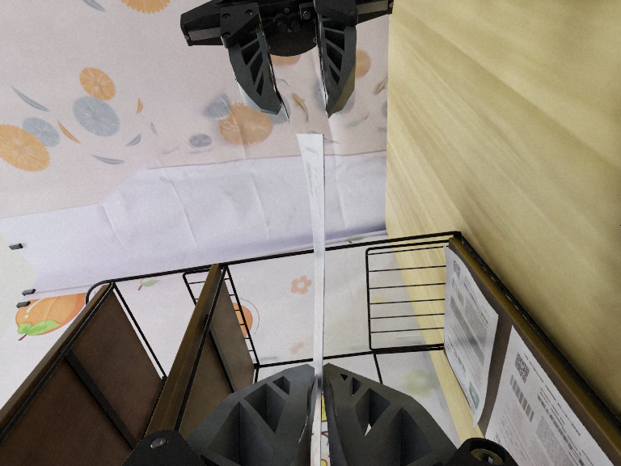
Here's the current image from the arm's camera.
In the wrist camera view, aligning the jaws with the rack at x=103, y=413 takes a move of 9.2in to the left and 6.6in down.
The gripper's remaining advance to be level with the rack at x=103, y=413 is 9.1in.
